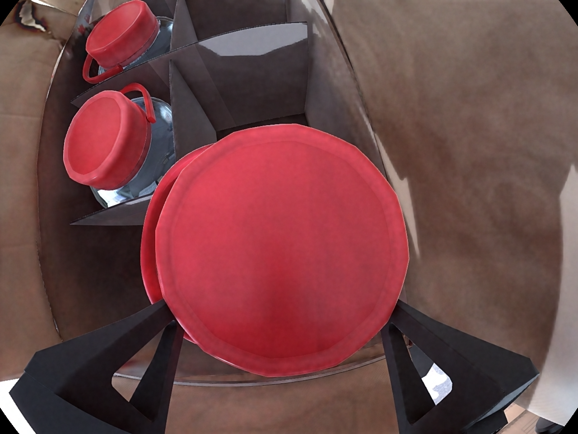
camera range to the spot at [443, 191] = 11.7 cm.
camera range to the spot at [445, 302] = 12.2 cm.
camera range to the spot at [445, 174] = 11.3 cm.
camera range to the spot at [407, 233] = 15.5 cm.
